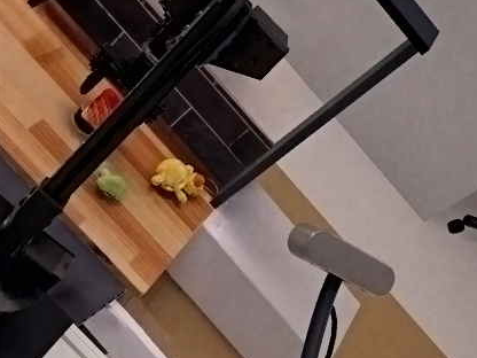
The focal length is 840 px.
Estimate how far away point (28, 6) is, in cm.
103.9
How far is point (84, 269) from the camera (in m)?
0.98
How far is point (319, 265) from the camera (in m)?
0.58
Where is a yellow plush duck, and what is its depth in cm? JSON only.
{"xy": [166, 178], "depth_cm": 102.5}
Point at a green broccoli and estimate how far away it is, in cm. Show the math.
Pixel: (110, 184)
Endpoints: (98, 177), (124, 194)
Apparent size = sqrt((124 - 98)**2 + (194 - 177)**2) = 31 px
Real size ~ 3.7 cm
Distance = focal length * real size / apparent size = 840 * 3.7 / 31 = 100.3 cm
